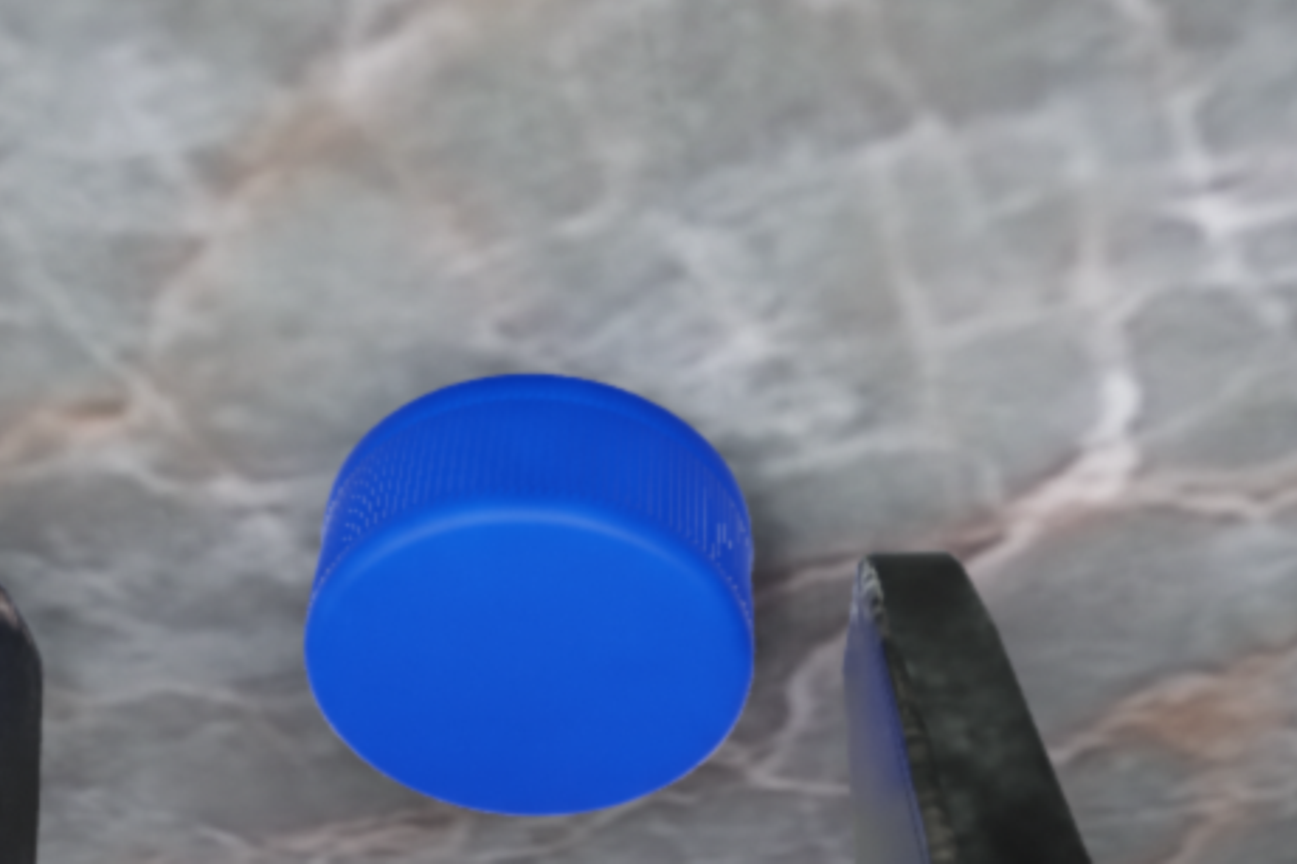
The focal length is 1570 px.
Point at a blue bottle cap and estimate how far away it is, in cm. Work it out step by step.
Pixel: (578, 659)
Opposite edges: (310, 595), (750, 595)
Size in the image = 750 - 310 = 440 px
Real size ≈ 2.8 cm
Distance = focal length · real size / size in the image = 1570 · 2.8 / 440 = 10.0 cm
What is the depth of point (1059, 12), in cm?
8.8
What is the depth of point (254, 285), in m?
0.099
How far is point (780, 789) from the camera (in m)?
0.129
